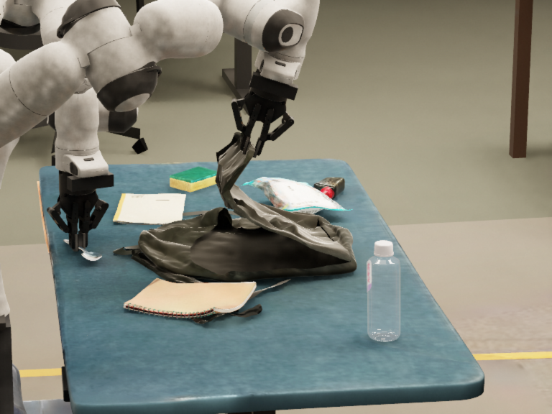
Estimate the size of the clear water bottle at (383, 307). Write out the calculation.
True size ~ 15.4 cm
Endpoints: (383, 257), (383, 341)
Apparent size = 341 - 257 = 84 px
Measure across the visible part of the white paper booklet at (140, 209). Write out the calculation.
True size ~ 14.3 cm
Endpoints: (117, 209), (183, 209)
Apparent size = 183 - 117 = 66 px
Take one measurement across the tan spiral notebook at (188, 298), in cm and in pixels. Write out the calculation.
True size ~ 21.7 cm
Endpoints: (134, 297), (246, 301)
Apparent size = sqrt((246 - 134)**2 + (301 - 297)**2) = 112 px
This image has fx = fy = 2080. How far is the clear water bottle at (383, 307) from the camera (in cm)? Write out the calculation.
Depth = focal length * true size / apparent size = 2080 * 15.4 / 84 = 381.3 cm
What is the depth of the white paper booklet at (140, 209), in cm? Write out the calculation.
Depth = focal length * true size / apparent size = 2080 * 14.3 / 66 = 450.7 cm
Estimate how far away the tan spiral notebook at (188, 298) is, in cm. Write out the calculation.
Depth = focal length * true size / apparent size = 2080 * 21.7 / 112 = 403.0 cm
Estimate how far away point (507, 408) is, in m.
5.476
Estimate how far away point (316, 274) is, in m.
4.064
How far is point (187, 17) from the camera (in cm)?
364.9
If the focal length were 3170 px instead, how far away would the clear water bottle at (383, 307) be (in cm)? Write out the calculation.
Depth = focal length * true size / apparent size = 3170 * 15.4 / 84 = 581.2 cm
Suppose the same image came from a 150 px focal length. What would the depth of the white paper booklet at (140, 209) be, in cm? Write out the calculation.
Depth = focal length * true size / apparent size = 150 * 14.3 / 66 = 32.5 cm
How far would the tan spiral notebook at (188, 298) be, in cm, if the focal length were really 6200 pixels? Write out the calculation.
Depth = focal length * true size / apparent size = 6200 * 21.7 / 112 = 1201.2 cm
